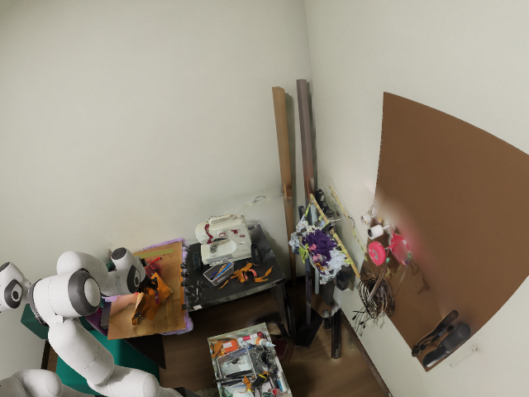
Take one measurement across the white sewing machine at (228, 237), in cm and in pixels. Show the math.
Actual span ≈ 25.4 cm
Edge pixels: (201, 243), (248, 233)
Apparent span = √((248 − 201)² + (243 − 233)²) = 48 px
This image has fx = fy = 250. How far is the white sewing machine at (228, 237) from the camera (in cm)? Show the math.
Depth = focal length × actual span / apparent span = 250 × 25.4 / 48 = 132.3 cm
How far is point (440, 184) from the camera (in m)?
0.59
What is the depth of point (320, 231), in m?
1.22
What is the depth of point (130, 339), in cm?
119.6
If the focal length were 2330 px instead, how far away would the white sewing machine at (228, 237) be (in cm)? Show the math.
Depth = focal length × actual span / apparent span = 2330 × 25.4 / 48 = 1233.0 cm
